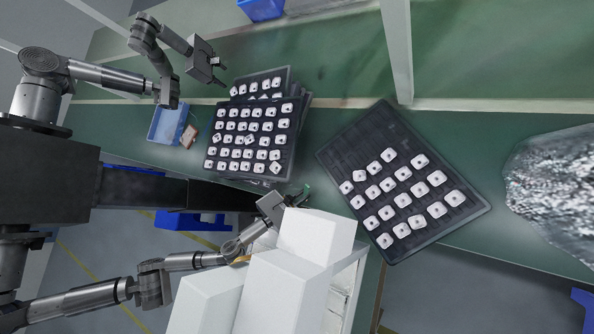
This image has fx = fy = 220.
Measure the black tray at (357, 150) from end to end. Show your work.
True span ≈ 44.3 cm
Opposite edges: (359, 116), (442, 238)
Span in pixels = √((442 - 359)² + (238 - 116)²) = 148 px
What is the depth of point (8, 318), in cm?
58.0
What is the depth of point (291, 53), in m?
1.004
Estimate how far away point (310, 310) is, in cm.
37.8
